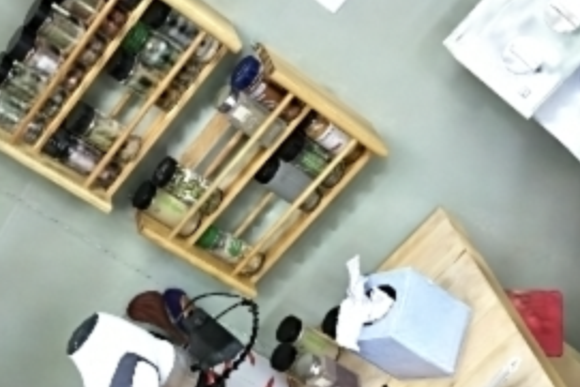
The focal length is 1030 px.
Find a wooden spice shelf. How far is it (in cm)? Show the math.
Position in the image: (287, 80)
Endpoints: (199, 267), (325, 90)
Apparent size = √((325 − 199)² + (267 − 90)²) = 217 px
Real size ≈ 32.9 cm
Distance from the camera = focal length × real size ÷ apparent size = 1030 × 32.9 ÷ 217 = 156.2 cm
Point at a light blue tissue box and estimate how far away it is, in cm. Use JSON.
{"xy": [431, 338], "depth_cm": 147.4}
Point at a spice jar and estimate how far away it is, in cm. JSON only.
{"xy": [309, 157], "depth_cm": 155.6}
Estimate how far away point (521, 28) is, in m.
1.38
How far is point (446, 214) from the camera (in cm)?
168.5
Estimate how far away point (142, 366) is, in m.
1.35
